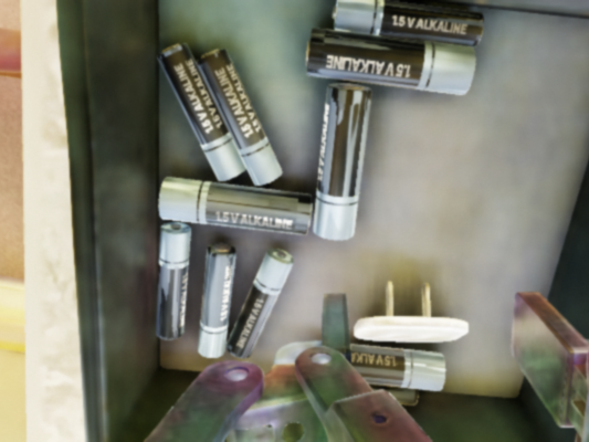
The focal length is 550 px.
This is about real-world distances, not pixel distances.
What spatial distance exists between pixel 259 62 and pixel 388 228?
72mm

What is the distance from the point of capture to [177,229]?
0.619 ft

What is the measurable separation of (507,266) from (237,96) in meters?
0.11

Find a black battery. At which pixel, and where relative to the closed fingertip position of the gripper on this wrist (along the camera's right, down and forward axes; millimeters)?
(336, 208), offset (-28, -34, 6)

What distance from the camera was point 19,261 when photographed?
0.86 metres

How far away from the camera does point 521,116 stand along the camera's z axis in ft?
0.58

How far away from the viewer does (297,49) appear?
0.17 meters

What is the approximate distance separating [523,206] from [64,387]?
0.20m

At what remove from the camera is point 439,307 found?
0.20m

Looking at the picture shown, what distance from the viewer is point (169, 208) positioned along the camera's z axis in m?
0.18

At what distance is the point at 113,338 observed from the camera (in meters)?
0.17

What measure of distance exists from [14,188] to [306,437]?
0.82 meters

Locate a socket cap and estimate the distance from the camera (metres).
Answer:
(384,325), 0.177 metres

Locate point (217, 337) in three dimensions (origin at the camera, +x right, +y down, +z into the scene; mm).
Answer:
(-28, 43, 201)

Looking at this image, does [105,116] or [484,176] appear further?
[484,176]

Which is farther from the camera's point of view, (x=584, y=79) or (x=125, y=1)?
(x=584, y=79)

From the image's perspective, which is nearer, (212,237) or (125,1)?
(125,1)

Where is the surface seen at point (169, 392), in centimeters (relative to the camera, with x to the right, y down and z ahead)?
(-4.8, 6.6, 21.0)

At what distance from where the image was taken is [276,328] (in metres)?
0.21
